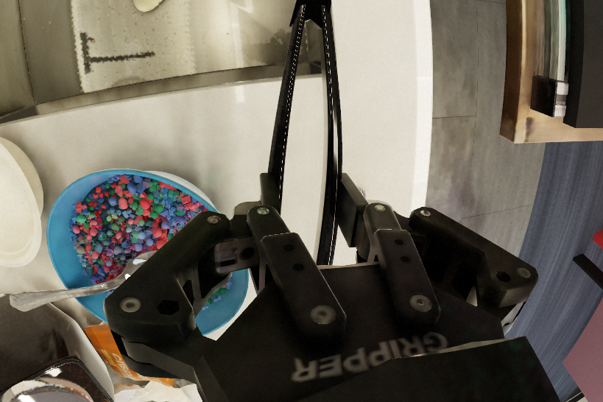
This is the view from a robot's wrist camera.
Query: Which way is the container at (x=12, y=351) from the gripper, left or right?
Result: left
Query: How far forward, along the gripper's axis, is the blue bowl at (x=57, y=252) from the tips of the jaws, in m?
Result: 0.059 m
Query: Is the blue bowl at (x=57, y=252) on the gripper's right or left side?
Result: left
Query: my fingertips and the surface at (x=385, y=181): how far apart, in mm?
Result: 149 mm
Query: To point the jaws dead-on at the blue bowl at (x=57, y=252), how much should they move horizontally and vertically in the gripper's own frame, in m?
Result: left 0.198 m / down 0.092 m
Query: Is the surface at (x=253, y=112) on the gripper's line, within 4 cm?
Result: yes
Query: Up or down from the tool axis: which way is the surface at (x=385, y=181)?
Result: down
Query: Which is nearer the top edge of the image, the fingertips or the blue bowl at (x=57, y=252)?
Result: the fingertips
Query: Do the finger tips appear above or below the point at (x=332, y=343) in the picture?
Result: above
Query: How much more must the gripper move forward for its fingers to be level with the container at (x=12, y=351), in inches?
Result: 0.9 in
